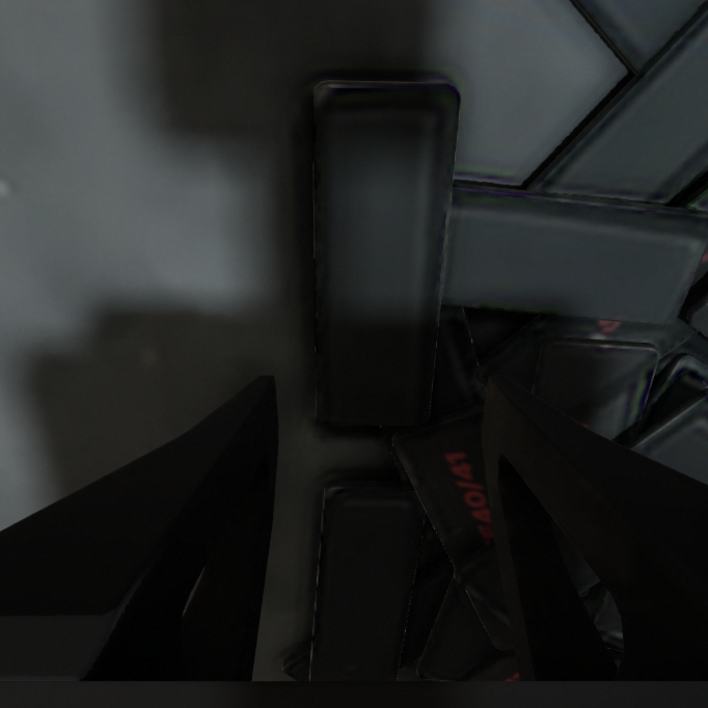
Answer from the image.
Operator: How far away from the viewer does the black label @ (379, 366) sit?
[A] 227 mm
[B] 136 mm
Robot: B
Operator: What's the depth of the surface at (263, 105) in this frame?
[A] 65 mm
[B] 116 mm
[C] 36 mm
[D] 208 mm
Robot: B
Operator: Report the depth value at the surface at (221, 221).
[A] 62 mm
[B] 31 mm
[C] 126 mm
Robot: C
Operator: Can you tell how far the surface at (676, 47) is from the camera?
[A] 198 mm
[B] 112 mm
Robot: B
